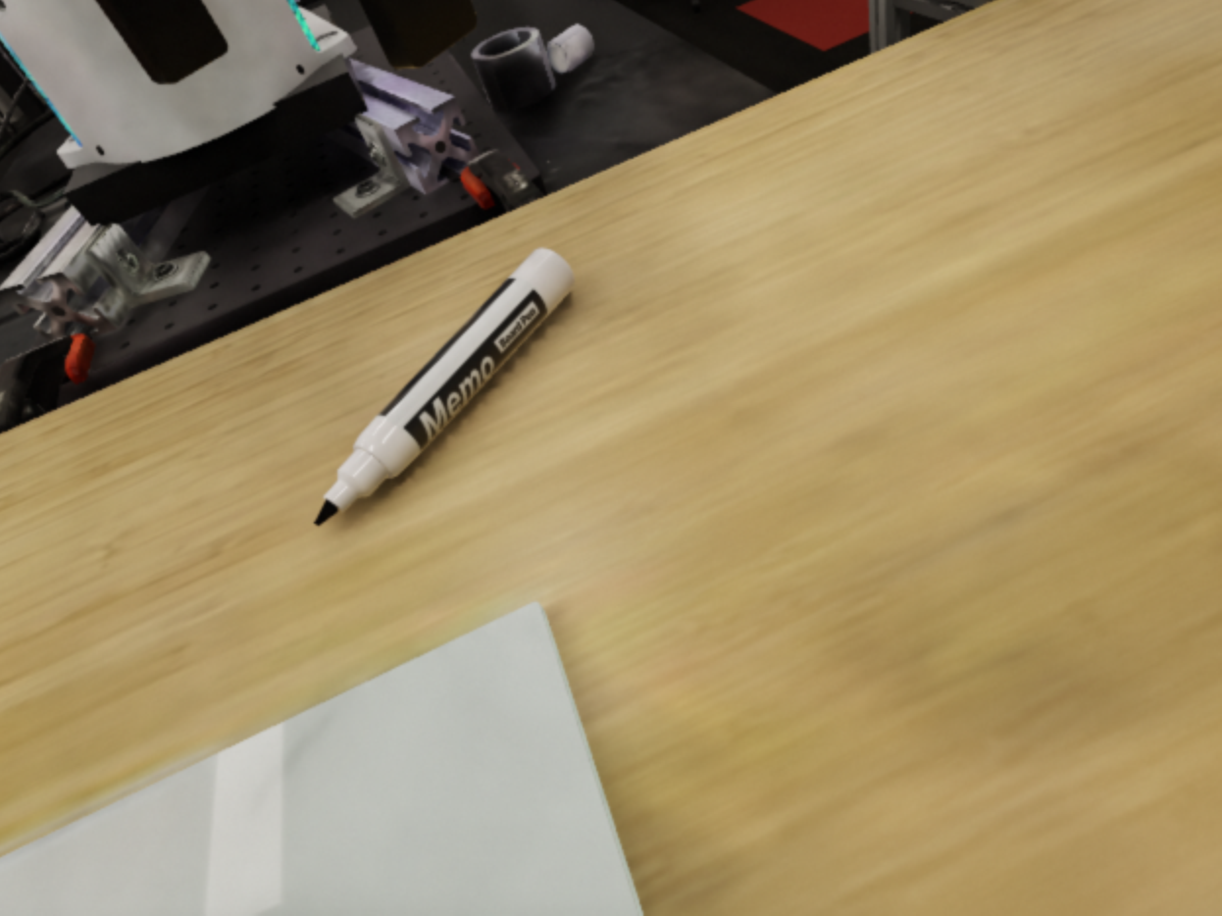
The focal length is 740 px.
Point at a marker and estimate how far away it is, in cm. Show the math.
Pixel: (489, 326)
Endpoints: (314, 522), (564, 259)
Apparent size = √((564 - 314)² + (522 - 259)²) = 363 px
Physical size ≈ 11.4 cm
Distance from the camera = focal length × physical size / apparent size = 740 × 11.4 / 363 = 23.2 cm
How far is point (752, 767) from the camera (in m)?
0.138
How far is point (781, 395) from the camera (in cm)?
20.0
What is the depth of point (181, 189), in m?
0.427
